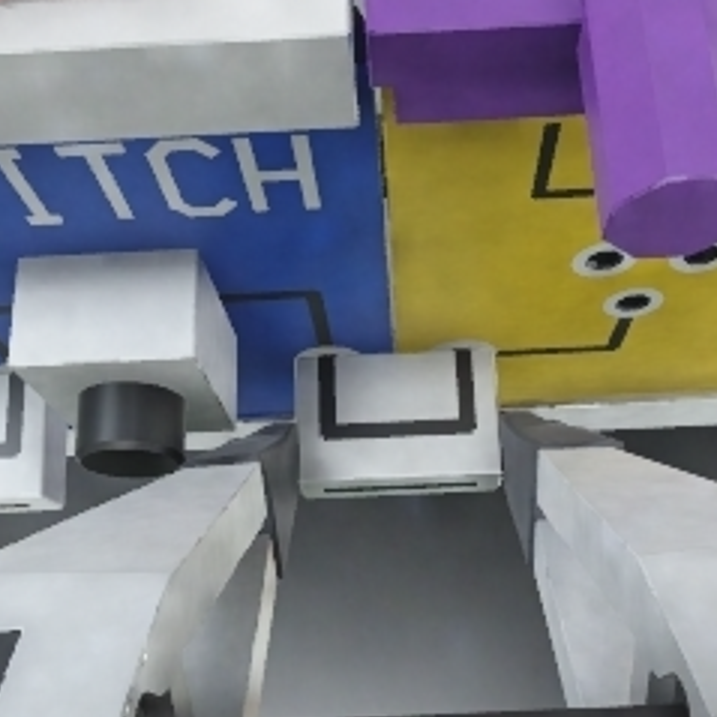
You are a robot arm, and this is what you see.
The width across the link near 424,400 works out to 25 millimeters.
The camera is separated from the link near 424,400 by 162 millimeters.
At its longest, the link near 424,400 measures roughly 36 millimeters.
